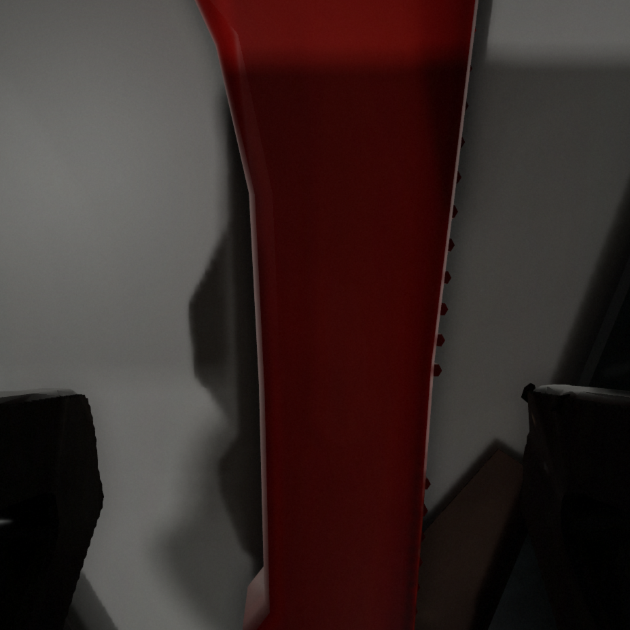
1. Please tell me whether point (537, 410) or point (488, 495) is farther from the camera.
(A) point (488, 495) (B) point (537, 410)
(A) point (488, 495)
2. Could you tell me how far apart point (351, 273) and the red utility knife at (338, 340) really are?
0.009 meters
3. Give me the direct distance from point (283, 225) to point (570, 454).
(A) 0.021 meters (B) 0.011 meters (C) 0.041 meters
(C) 0.041 meters
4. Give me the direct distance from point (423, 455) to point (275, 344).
0.025 meters
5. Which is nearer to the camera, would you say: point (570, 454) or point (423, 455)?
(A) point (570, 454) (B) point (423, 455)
(A) point (570, 454)
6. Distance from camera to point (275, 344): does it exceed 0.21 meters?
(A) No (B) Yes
(A) No
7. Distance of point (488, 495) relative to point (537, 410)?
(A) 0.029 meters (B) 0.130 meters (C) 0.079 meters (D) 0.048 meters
(D) 0.048 meters
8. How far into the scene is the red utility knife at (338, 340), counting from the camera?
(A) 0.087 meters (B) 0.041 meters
(A) 0.087 meters
